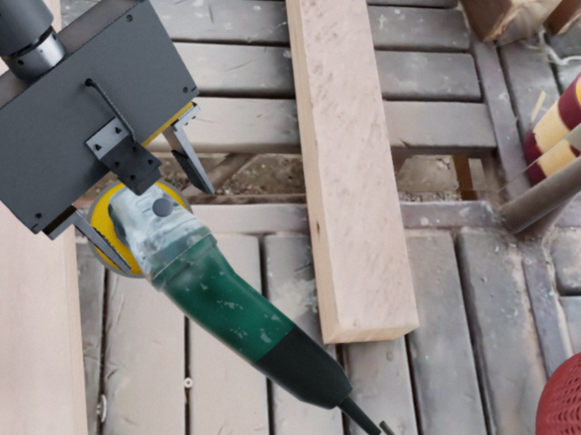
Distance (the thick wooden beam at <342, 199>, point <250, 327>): 15cm.
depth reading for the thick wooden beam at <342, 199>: 57cm.
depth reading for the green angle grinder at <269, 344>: 53cm.
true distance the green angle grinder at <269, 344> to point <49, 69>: 29cm.
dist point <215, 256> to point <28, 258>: 16cm.
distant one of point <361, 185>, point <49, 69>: Point <361, 185>.
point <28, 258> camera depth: 50cm.
